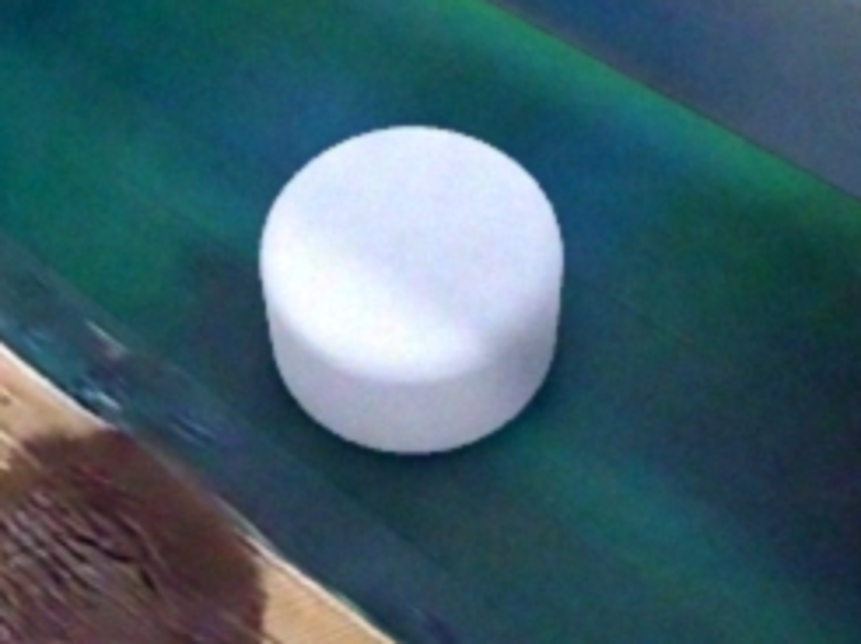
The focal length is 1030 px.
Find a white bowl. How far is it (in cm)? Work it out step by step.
Location: (470, 274)
Opposite edges: (411, 126), (411, 451)
Size in pixels = 451 - 126 = 325 px
True size ≈ 17.0 cm
Depth = focal length * true size / size in pixels = 1030 * 17.0 / 325 = 53.9 cm
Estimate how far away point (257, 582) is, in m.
0.500
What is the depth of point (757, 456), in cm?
54.3
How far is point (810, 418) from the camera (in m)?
0.553
